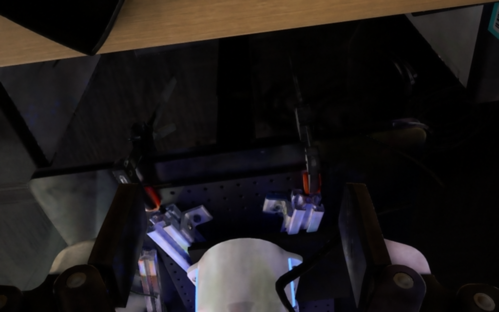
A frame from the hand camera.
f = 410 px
How much farther forward along the approach axis is the spot at column 23, row 48 than the fingertips in centimetres? About 33.8 centimeters, forward only.
What lateral correction lines the TCP up with the spot at column 23, row 48 in centimetres? Estimate: 26.0 centimeters to the left.
The gripper must shift which way to line up with the spot at column 128, row 11, left or right? Hmm, left.
The gripper must shift which way to line up with the spot at column 416, row 10, left or right? Right, as far as I can tell.
The spot at column 128, row 11 — how far ahead of the fingertips along the approach axis in centimetres? 33.9 centimeters ahead.
How far forward of the tool tip is the spot at column 416, row 10, along the tool axis in centimetres? Around 35.0 centimeters to go.
